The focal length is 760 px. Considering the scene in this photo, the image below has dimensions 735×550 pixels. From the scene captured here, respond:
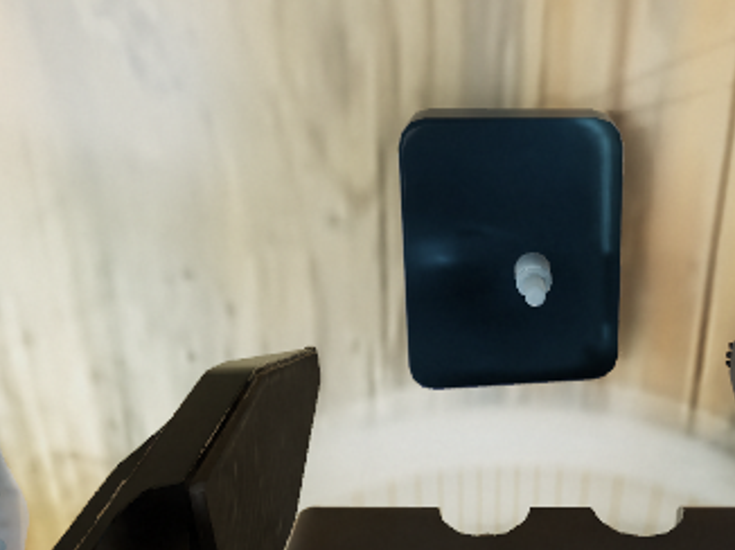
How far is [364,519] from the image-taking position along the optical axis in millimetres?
50

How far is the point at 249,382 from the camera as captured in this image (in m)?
0.104

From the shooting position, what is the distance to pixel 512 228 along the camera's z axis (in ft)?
0.514

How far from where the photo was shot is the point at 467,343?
0.168 meters

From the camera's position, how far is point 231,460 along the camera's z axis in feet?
0.304

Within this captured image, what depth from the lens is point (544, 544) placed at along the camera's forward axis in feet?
0.149

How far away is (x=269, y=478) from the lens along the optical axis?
0.106 metres
